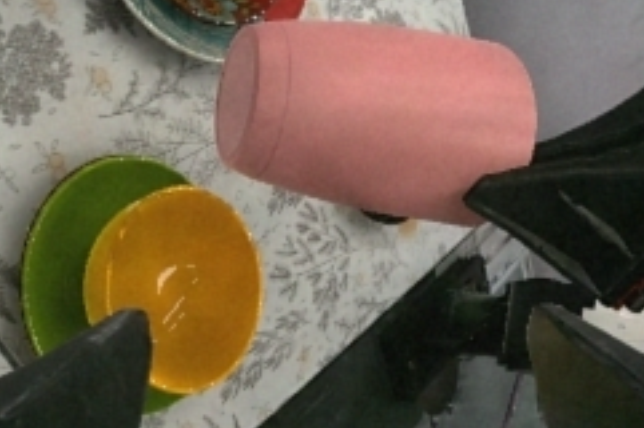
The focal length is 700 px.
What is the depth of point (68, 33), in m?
0.378
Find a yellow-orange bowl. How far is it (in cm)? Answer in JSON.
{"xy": [193, 258], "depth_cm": 41.2}
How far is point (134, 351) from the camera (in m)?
0.133
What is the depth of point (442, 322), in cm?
66.6
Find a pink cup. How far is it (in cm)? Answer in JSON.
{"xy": [383, 156], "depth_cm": 23.7}
